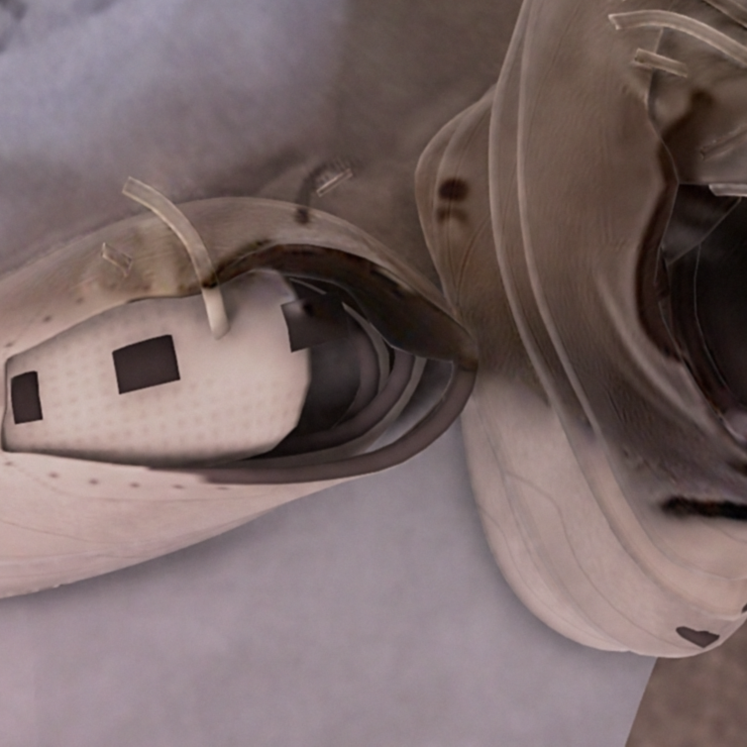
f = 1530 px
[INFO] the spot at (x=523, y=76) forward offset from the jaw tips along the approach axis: 40.8 centimetres
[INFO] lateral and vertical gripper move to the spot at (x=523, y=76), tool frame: Right by 7.6 centimetres and down by 9.9 centimetres
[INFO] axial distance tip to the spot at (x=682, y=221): 30.7 centimetres
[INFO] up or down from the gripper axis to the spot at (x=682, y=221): Down
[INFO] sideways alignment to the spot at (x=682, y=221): Right by 10.5 centimetres
